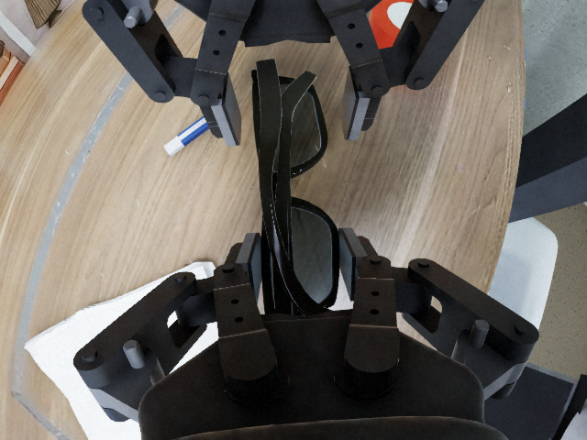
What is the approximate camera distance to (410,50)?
11.0 centimetres

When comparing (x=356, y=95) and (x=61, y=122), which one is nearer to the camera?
(x=356, y=95)

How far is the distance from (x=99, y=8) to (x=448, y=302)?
5.90 inches

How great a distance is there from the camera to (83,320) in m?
0.23

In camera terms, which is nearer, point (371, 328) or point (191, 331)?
point (371, 328)

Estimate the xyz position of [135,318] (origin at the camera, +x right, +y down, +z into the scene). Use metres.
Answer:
(-0.050, 0.031, 0.083)

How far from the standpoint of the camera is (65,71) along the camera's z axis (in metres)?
0.30

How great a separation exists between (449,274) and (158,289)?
0.350 feet

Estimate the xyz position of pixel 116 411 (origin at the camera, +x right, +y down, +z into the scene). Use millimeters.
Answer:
(-53, 57, 66)

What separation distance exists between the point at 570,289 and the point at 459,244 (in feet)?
5.05

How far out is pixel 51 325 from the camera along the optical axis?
0.25 m

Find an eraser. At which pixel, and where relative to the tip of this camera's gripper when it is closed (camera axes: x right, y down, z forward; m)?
(198, 130), offset (-0.095, -0.103, 0.117)

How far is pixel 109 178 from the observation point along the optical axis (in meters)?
0.27

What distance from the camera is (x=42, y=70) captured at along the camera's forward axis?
0.31 meters

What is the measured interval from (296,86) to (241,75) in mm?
166

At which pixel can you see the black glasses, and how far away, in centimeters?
(312,257), 15.5 centimeters

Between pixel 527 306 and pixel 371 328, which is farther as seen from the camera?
pixel 527 306

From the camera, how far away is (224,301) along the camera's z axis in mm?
84

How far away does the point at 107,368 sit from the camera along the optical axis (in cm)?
6.4
